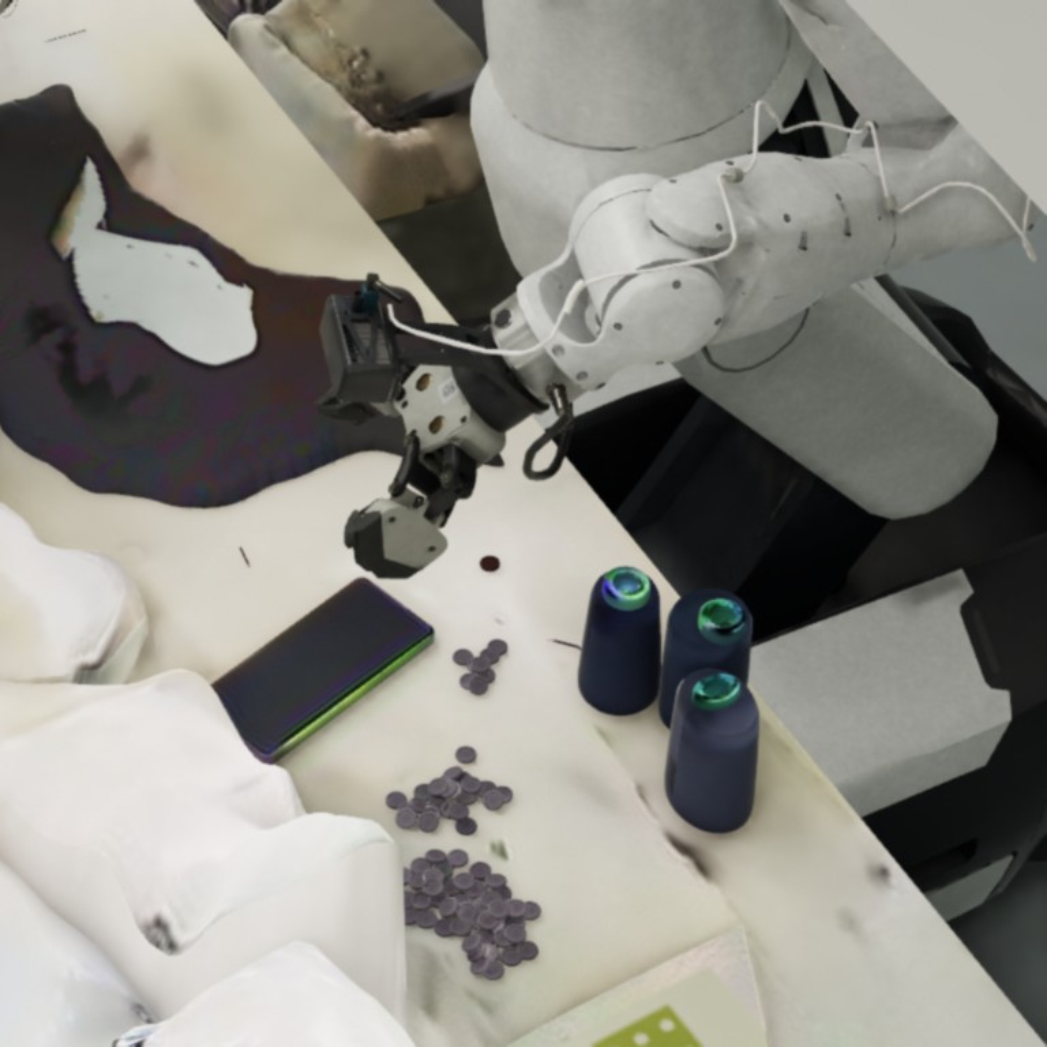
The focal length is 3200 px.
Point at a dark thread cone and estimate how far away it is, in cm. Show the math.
Location: (620, 672)
Edges: (582, 640), (661, 640)
Span in the image = 661 − 582 = 79 px
Physical span ≈ 5.4 cm
Distance = focal length × physical span / span in the image = 3200 × 5.4 / 79 = 218.7 cm
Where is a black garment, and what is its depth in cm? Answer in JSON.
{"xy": [145, 371], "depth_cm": 244.5}
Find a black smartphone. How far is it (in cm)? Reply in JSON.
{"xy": [285, 708], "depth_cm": 220.5}
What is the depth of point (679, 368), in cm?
245.5
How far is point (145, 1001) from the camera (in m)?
2.005
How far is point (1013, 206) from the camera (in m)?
2.099
